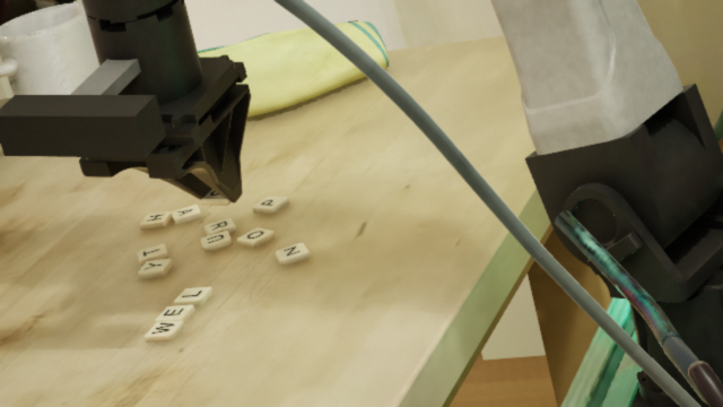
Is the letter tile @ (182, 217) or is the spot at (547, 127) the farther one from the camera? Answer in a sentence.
Of the two, the letter tile @ (182, 217) and the spot at (547, 127), the farther is the letter tile @ (182, 217).
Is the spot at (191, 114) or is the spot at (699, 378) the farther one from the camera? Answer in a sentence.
Of the two, the spot at (191, 114) and the spot at (699, 378), the farther is the spot at (191, 114).
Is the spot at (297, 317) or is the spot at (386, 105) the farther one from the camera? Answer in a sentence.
Of the two, the spot at (297, 317) and the spot at (386, 105), the farther is the spot at (386, 105).
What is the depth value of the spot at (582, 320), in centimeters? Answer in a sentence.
In this image, the depth of the spot at (582, 320) is roughly 146.0cm.
